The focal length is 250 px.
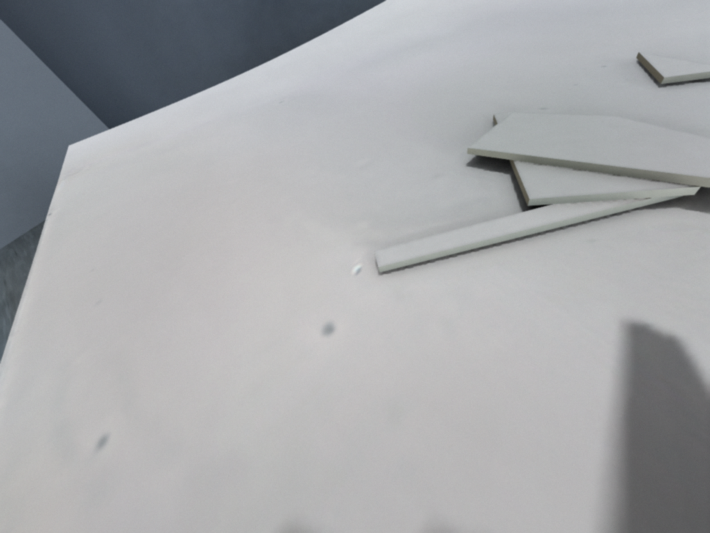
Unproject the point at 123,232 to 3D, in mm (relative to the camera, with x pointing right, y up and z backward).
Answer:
(-124, 18, -134)

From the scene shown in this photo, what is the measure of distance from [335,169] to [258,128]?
0.131 meters

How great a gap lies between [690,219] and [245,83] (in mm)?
518

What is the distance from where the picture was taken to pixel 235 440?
0.052m

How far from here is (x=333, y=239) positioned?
90 millimetres

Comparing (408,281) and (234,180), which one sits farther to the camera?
(234,180)

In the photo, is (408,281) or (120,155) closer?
(408,281)

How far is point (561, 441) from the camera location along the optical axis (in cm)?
4.1

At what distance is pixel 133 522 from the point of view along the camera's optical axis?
0.154 feet

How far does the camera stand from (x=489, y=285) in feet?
0.207

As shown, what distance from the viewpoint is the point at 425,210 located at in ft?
0.291

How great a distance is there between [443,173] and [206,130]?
0.850 feet

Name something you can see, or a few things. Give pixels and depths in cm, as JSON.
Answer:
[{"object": "white angular panel", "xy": [539, 188], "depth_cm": 7.5}, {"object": "narrow off-white offcut", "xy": [421, 249], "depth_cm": 7.2}, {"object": "off-white flat scrap", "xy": [648, 158], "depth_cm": 6.9}]

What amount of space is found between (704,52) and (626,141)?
0.347ft

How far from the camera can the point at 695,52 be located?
0.386ft

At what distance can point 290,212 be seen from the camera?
0.357ft

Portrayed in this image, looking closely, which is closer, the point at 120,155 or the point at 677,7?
the point at 677,7

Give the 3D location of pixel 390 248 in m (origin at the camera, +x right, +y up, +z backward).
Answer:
(0.011, 0.005, -0.075)
